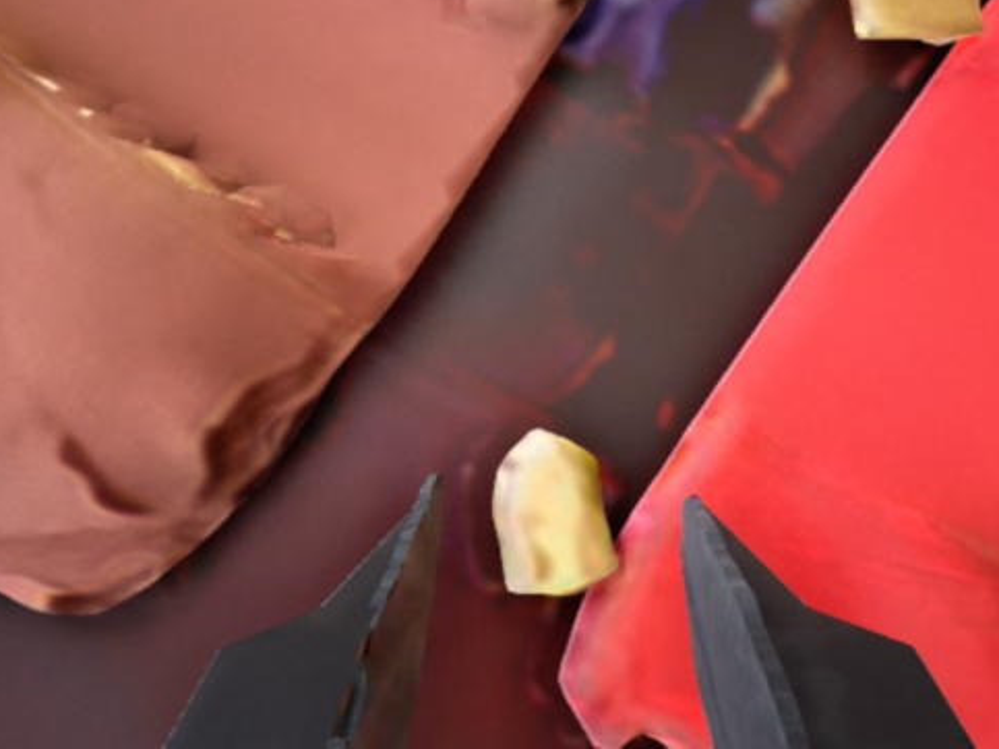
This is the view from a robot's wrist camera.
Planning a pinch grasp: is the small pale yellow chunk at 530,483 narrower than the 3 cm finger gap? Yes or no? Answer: yes
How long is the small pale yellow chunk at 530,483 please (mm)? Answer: 22 mm
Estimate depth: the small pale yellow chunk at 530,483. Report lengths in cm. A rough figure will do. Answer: 10 cm
